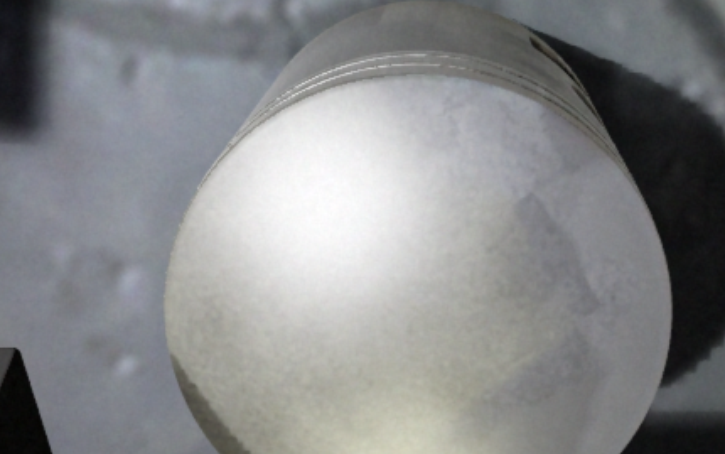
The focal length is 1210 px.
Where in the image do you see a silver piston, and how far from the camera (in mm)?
[467,375], 130 mm

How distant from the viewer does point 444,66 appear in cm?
13.1

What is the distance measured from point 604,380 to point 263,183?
0.043 meters

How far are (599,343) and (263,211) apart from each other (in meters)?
0.039

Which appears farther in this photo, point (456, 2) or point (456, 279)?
point (456, 2)

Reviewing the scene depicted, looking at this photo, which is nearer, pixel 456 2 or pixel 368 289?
pixel 368 289

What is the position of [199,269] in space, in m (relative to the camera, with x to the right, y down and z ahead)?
(-0.018, 0.005, 0.133)

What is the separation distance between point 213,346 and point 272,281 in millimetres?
11

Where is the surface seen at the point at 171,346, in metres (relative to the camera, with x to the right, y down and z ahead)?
(-0.021, 0.013, 0.137)

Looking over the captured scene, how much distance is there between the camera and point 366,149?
0.126 metres

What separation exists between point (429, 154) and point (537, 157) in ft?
0.037

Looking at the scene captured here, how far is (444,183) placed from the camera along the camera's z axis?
0.125m

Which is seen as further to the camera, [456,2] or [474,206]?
[456,2]

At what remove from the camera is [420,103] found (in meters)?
0.126

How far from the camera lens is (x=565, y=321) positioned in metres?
0.129

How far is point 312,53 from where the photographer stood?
16.3cm

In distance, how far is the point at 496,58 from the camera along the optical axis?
14.1 cm

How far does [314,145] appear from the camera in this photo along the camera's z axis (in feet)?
0.417
